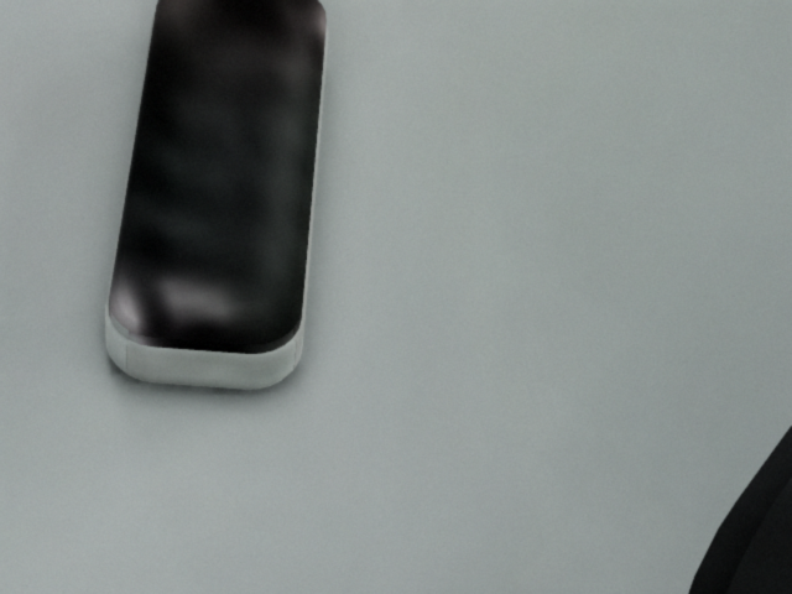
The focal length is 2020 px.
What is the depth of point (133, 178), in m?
0.514
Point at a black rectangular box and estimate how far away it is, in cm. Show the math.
Position in the image: (207, 207)
Opposite edges: (126, 182), (315, 198)
Size in pixels = √((315 − 126)² + (198 − 182)²) = 190 px
Real size ≈ 4.8 cm
Distance from the camera = focal length × real size / size in pixels = 2020 × 4.8 / 190 = 51.0 cm
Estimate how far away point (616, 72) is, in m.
0.583
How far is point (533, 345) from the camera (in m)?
0.518
